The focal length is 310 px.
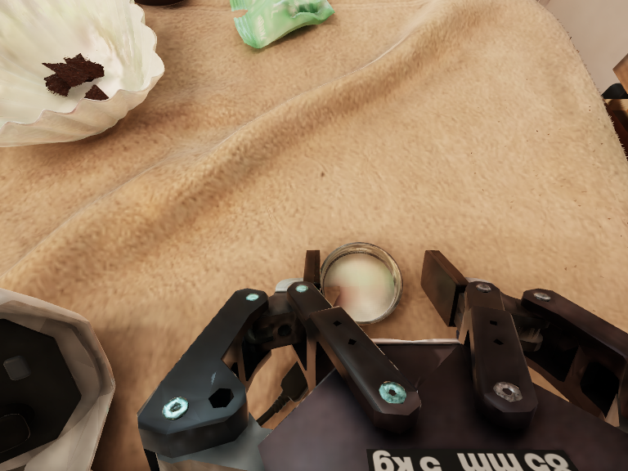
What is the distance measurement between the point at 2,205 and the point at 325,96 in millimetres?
222

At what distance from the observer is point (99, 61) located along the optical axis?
0.257 m

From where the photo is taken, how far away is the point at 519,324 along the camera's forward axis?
4.49 inches

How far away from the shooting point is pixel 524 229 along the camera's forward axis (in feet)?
0.630

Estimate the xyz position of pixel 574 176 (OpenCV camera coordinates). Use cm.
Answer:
(17.5, -4.0, 20.8)

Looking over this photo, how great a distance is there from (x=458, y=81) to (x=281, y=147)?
15.7cm

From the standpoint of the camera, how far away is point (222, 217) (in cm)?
19.6

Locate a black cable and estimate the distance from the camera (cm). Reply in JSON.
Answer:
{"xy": [297, 384], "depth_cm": 14.8}

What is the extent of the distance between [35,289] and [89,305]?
2.6 centimetres

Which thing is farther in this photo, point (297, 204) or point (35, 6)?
point (35, 6)

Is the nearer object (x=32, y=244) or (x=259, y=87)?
(x=32, y=244)

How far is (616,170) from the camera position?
0.211m

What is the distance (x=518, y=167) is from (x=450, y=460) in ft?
0.702

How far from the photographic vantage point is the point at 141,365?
161 mm

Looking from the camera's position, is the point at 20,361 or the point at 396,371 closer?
the point at 396,371

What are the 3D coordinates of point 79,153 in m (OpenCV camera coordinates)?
(-0.162, -0.057, 0.215)

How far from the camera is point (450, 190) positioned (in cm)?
20.7

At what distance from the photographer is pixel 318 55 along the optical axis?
10.31 inches
